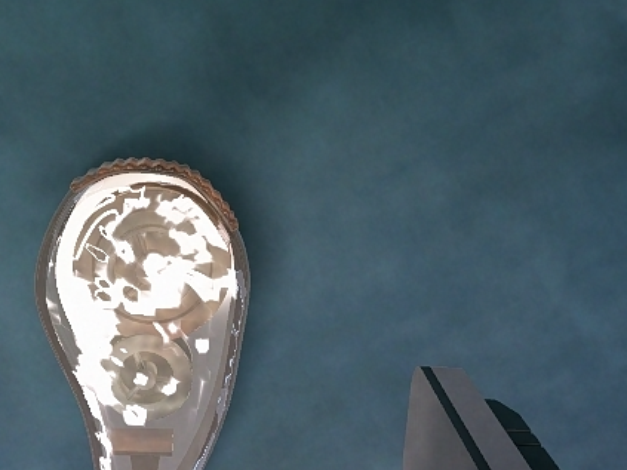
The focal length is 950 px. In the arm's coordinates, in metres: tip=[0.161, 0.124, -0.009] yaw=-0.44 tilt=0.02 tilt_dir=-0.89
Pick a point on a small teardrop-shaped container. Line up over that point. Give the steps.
Small teardrop-shaped container: at (146, 267)
Going straight down, the gripper lands at: (195, 315)
Gap right in the picture ≈ -0.011 m
Gap up in the picture ≈ 0.010 m
Picture right, in the arm's axes = (cos(yaw), sin(yaw)) = (cos(-0.44), sin(-0.44)) = (0.905, -0.426)
Picture up, in the arm's axes = (-sin(yaw), cos(yaw)) = (0.426, 0.905)
Move = gap right × picture right + gap up × picture up = -0.011 × (0.905, -0.426) + 0.010 × (0.426, 0.905) = (-0.006, 0.014) m
Target = tip + move = (0.161, 0.124) + (-0.006, 0.014) = (0.155, 0.138) m
Distance to move = √((-0.006)² + 0.014²) = 0.015 m
Lined up before the move (within 0.02 m)? 0.015 < 0.02, so yes
